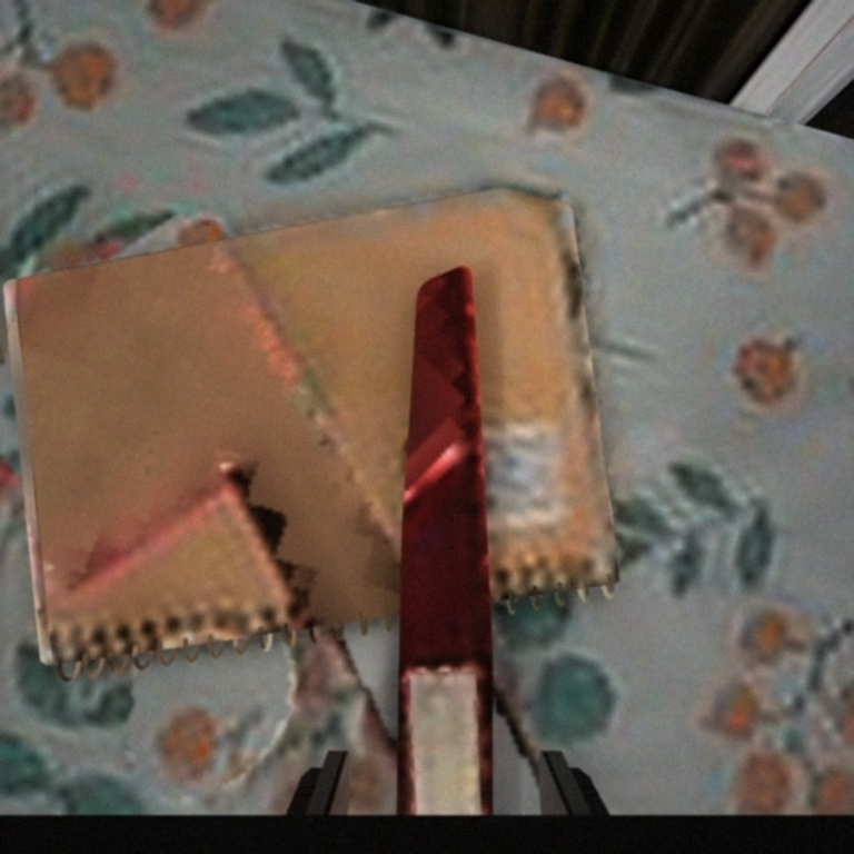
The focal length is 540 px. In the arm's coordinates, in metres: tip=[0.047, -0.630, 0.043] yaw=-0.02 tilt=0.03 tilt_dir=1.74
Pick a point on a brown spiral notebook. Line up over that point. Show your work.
Brown spiral notebook: at (230, 447)
Spot straight below the gripper: (443, 764)
Offset right in the picture ≈ -0.079 m
Offset up in the picture ≈ 0.112 m
Picture right, in the arm's axes = (cos(yaw), sin(yaw)) = (cos(-0.02), sin(-0.02)) = (1.000, -0.020)
Picture up, in the arm's axes = (-sin(yaw), cos(yaw)) = (0.020, 1.000)
Move = offset right × picture right + offset up × picture up = -0.079 × (1.000, -0.020) + 0.112 × (0.020, 1.000) = (-0.077, 0.114) m
Target = tip + move = (0.047, -0.630) + (-0.077, 0.114) = (-0.030, -0.516) m
Distance to move = √((-0.077)² + 0.114²) = 0.138 m
Lined up before moving (within 0.02 m)? 0.138 ≥ 0.02, so no
